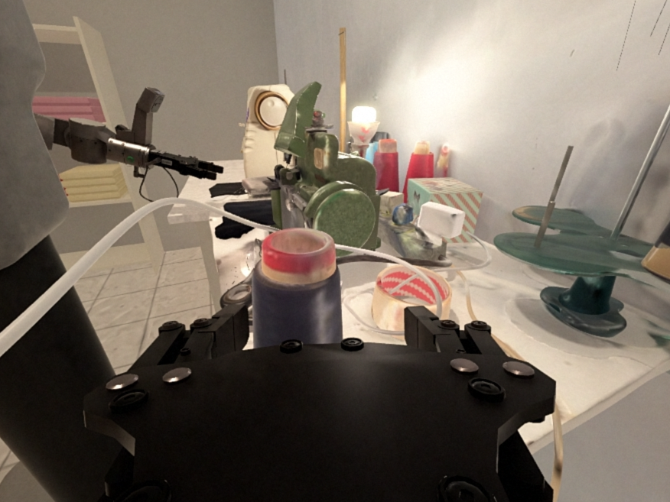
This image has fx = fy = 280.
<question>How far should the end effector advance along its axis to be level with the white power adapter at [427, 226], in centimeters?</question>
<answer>33.4cm</answer>
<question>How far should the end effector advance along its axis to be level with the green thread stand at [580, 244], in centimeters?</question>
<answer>18.6cm</answer>
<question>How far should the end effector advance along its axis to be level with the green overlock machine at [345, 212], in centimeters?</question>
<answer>25.5cm</answer>
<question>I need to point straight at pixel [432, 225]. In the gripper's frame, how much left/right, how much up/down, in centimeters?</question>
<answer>right 16.6cm and up 4.4cm</answer>
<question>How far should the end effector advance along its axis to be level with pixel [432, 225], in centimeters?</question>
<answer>32.7cm</answer>
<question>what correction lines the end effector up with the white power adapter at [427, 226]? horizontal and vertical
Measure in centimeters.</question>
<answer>right 16.1cm and up 4.3cm</answer>
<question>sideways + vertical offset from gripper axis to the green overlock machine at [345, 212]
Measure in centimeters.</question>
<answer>right 2.3cm and up 6.3cm</answer>
